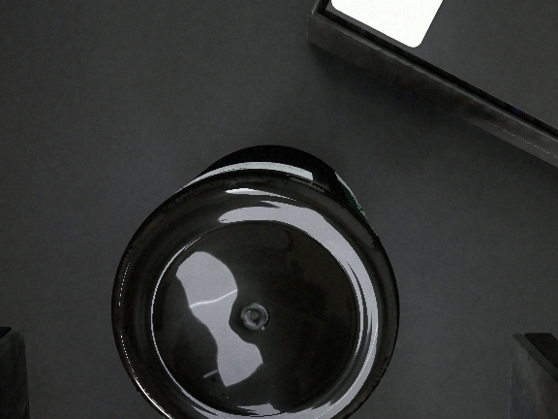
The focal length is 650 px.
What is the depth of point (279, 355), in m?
0.144
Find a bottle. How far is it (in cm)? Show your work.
Location: (263, 331)
Opposite edges: (114, 281), (396, 281)
Apparent size = 396 - 114 = 282 px
Real size: about 6.0 cm
Distance from the camera = focal length * real size / apparent size = 650 * 6.0 / 282 = 13.8 cm
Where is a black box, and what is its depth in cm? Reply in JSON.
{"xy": [520, 136], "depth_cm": 20.1}
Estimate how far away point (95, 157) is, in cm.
25.1
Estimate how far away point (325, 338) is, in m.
0.142
